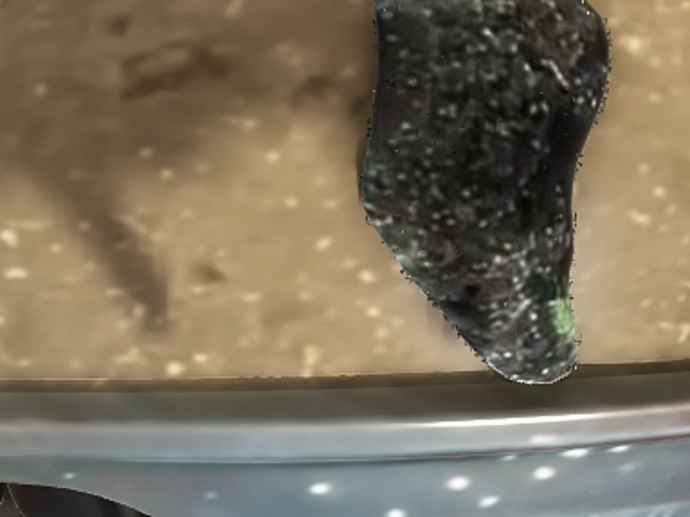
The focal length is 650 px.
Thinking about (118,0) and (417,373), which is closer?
(118,0)

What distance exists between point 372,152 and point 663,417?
14.0 cm

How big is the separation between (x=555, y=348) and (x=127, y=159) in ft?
0.52

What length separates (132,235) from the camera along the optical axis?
222 mm

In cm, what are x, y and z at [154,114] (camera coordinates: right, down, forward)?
(-6.4, -4.9, 20.8)

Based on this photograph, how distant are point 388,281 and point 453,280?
3.1 cm

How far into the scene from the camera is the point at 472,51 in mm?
173

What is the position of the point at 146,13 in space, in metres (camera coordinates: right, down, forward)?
(-0.066, -0.081, 0.198)

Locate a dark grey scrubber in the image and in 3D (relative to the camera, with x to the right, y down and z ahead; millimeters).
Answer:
(480, 182), at (38, -22, 182)

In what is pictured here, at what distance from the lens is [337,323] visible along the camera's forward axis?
0.23m

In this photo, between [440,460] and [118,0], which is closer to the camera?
[118,0]

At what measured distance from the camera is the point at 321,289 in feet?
0.74

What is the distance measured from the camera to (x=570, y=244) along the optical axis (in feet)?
0.64

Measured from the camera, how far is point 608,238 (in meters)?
0.21

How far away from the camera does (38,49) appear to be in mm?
202

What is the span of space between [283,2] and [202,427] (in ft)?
0.48

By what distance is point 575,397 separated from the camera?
0.713ft
